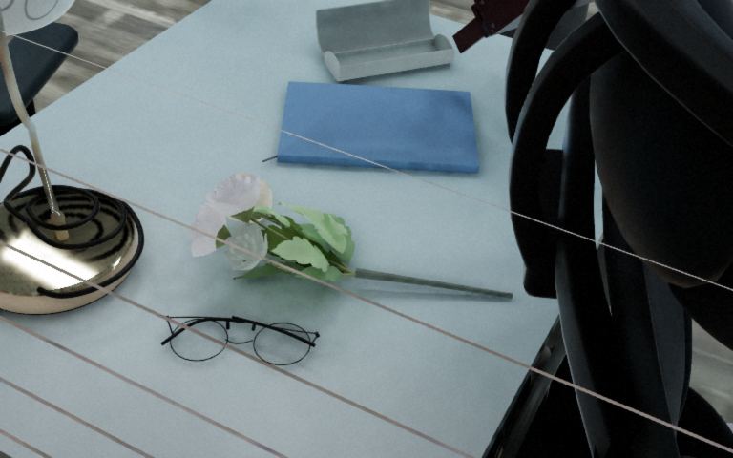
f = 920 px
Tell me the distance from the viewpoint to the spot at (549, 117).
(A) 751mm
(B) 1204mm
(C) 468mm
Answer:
(C)
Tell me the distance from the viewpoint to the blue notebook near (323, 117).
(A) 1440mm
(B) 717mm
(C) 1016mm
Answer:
(C)
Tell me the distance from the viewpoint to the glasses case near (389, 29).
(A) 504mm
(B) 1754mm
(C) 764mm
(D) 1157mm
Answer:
(D)
